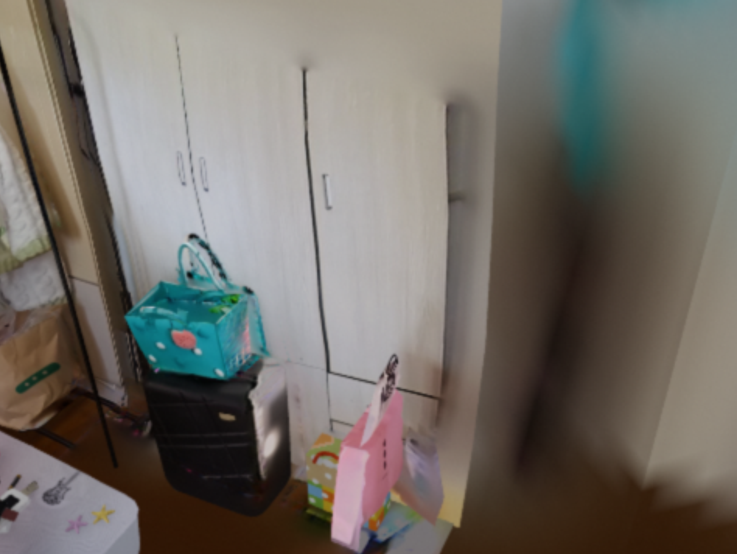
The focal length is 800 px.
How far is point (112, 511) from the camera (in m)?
1.705
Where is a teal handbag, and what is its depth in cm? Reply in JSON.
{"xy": [182, 333], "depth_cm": 215.2}
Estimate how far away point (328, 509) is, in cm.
238.4
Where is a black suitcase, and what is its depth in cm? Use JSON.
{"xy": [232, 425], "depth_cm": 220.1}
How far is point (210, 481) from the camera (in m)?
2.370
